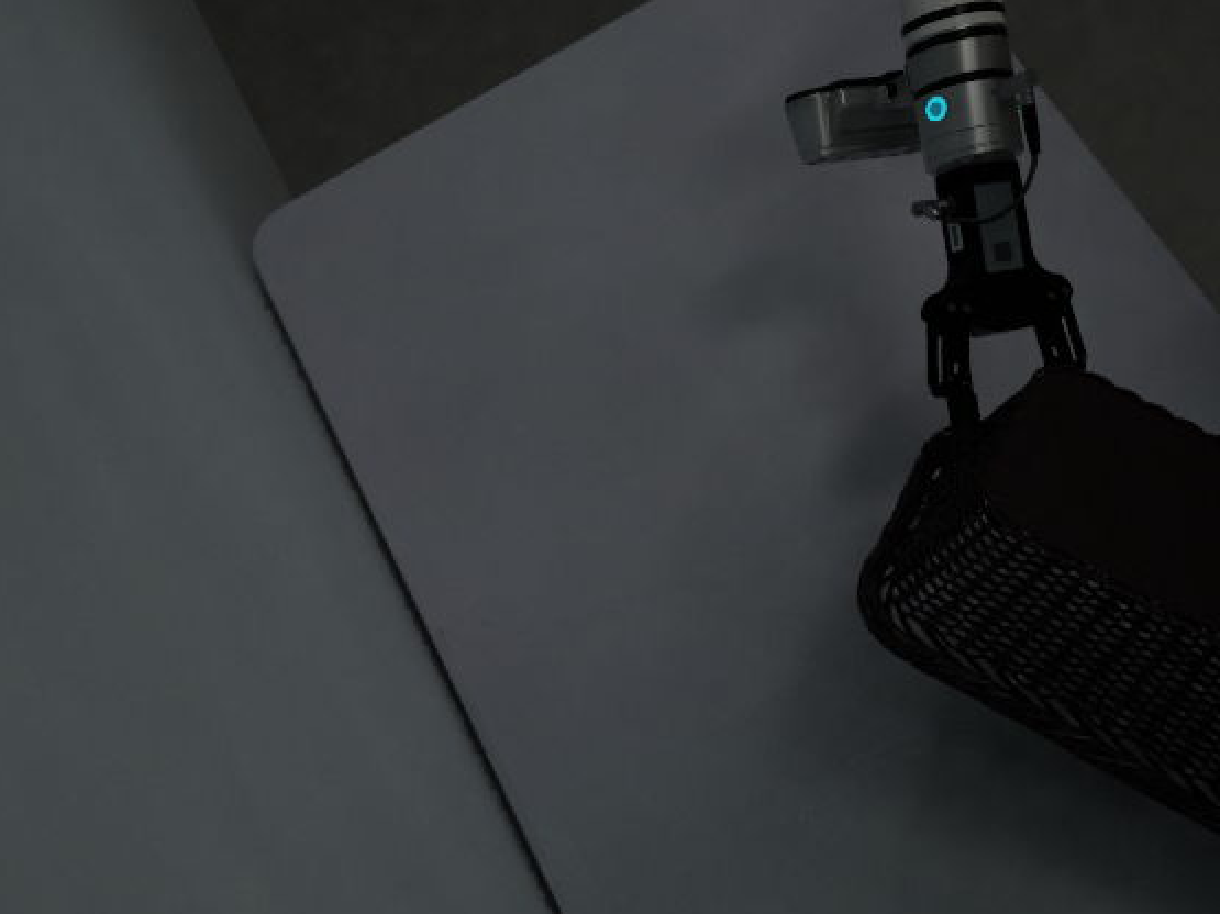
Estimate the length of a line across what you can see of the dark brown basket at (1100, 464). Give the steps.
Actual size ≈ 19.5 cm
Edge pixels: (1024, 724), (1191, 421)
Size in pixels = √((1191 - 1024)² + (724 - 421)²) = 346 px
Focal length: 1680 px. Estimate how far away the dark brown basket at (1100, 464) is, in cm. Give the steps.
Distance from the camera = focal length × actual size / size in pixels = 1680 × 19.5 / 346 = 94.7 cm
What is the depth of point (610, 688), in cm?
117.4
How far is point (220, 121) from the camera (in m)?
1.868
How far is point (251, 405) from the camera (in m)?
1.035
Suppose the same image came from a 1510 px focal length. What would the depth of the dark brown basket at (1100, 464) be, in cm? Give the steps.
Distance from the camera = focal length × actual size / size in pixels = 1510 × 19.5 / 346 = 85.1 cm
